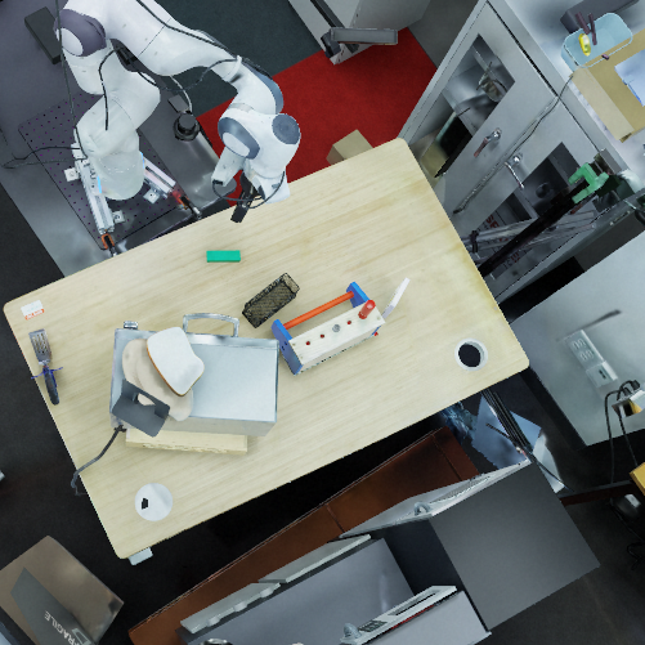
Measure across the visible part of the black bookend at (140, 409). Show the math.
Physical size ≈ 11.7 cm
Opposite edges: (119, 397), (164, 423)
Apparent size = √((164 - 119)² + (423 - 397)²) = 52 px
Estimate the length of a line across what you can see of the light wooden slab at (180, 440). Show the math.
Physical size ≈ 29.9 cm
Opposite edges: (126, 436), (247, 445)
Apparent size = √((247 - 126)² + (445 - 436)²) = 121 px
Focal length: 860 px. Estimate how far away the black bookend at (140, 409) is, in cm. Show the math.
Depth = focal length · physical size / apparent size = 860 · 11.7 / 52 = 193.5 cm
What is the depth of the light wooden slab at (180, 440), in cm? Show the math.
Depth = focal length · physical size / apparent size = 860 · 29.9 / 121 = 212.5 cm
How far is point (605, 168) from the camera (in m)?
2.17
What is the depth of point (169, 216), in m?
2.55
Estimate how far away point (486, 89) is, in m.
2.85
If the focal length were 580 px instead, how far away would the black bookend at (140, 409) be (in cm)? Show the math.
Depth = focal length · physical size / apparent size = 580 · 11.7 / 52 = 130.5 cm
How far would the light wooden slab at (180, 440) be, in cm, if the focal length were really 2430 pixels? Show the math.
Depth = focal length · physical size / apparent size = 2430 · 29.9 / 121 = 600.5 cm
